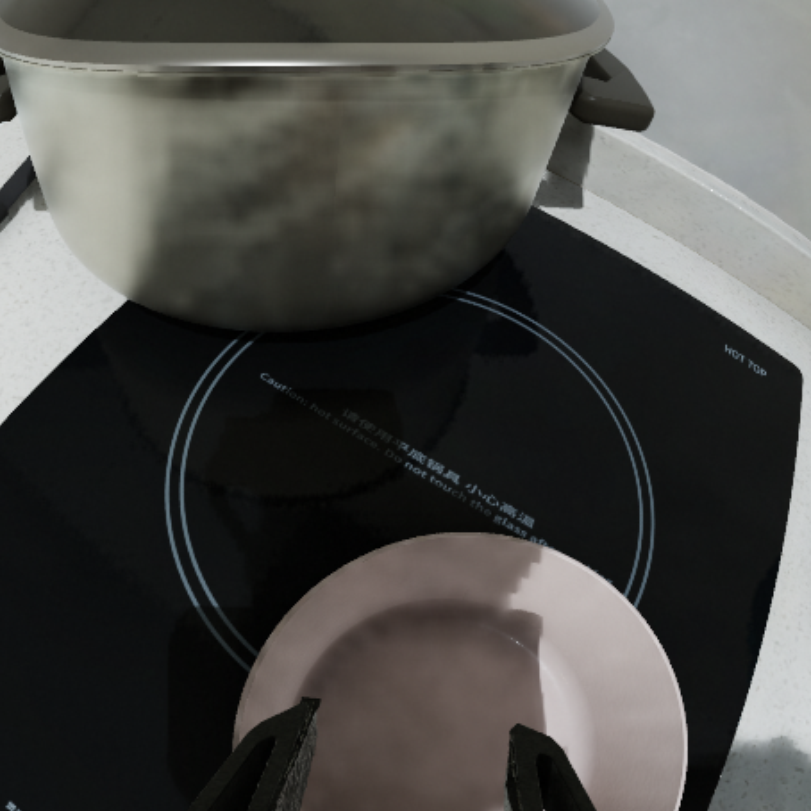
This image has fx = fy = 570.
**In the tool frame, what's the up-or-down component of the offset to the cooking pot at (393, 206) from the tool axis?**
92 millimeters up

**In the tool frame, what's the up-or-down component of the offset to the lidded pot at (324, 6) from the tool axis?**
139 millimeters up

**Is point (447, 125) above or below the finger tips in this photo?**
above

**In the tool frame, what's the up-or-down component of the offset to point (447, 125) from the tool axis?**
113 millimeters up

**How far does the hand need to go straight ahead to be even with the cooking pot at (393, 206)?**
~106 millimeters

